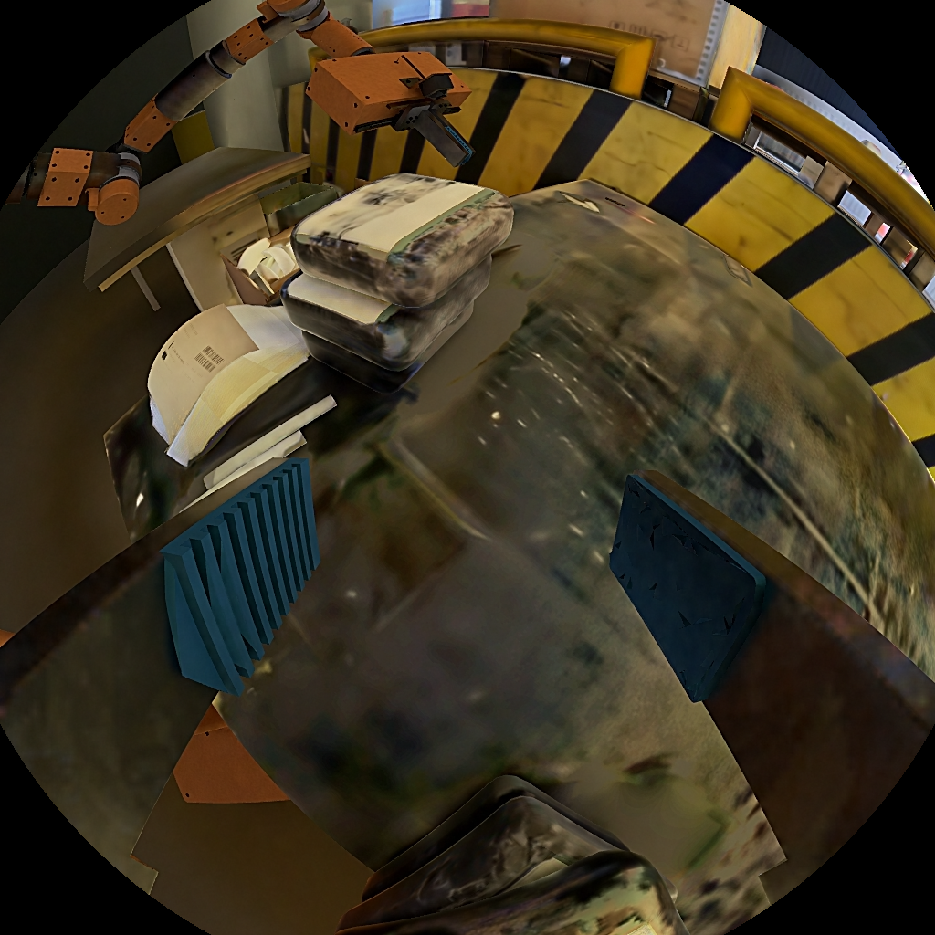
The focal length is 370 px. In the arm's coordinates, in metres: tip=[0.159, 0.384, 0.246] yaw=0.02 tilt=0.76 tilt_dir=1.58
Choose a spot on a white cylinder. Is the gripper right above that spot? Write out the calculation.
White cylinder: at (269, 439)
Spot straight below the gripper: (452, 608)
Error right in the image: about -0.178 m
Error up in the image: about 0.137 m
Image right, in the arm's axes = (cos(yaw), sin(yaw)) = (cos(0.02), sin(0.02)) = (1.000, 0.020)
Image up, in the arm's axes = (-sin(yaw), cos(yaw)) = (-0.020, 1.000)
Move = error right * image right + error up * image up = -0.178 * (1.000, 0.020) + 0.137 * (-0.020, 1.000) = (-0.181, 0.133) m
Goal = tip + move = (0.159, 0.384) + (-0.181, 0.133) = (-0.022, 0.517) m
Length of the move = sqrt((-0.181)^2 + 0.133^2) = 0.225 m
Lined up (within 0.02 m)? 0.225 >= 0.02, so no
